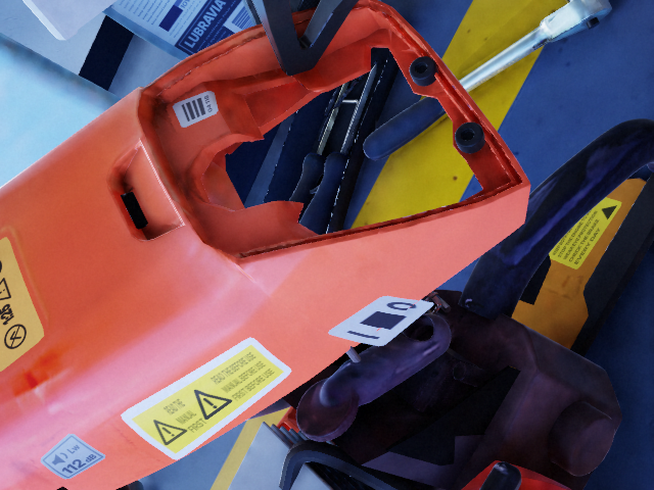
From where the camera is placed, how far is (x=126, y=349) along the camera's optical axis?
273 mm

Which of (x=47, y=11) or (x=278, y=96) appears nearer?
(x=47, y=11)

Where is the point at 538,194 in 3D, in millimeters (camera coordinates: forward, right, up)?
(454, 121, 29)

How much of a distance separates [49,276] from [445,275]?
0.146m

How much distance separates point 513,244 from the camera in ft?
1.445

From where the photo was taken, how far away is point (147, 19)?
0.730 m

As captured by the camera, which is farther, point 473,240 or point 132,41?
point 132,41

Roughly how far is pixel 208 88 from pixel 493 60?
0.384m

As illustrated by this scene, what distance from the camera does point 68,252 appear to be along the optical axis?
284 mm

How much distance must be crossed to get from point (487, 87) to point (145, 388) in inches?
18.74

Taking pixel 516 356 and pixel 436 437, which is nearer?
pixel 436 437

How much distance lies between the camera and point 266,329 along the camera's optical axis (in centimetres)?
27.7

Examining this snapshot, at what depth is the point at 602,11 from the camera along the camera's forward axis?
585 mm

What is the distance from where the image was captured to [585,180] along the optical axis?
450mm

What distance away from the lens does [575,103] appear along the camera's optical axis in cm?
60.0

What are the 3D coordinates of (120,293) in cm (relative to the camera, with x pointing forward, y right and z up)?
(27.3, -7.1, -1.7)

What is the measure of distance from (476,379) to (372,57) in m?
0.437
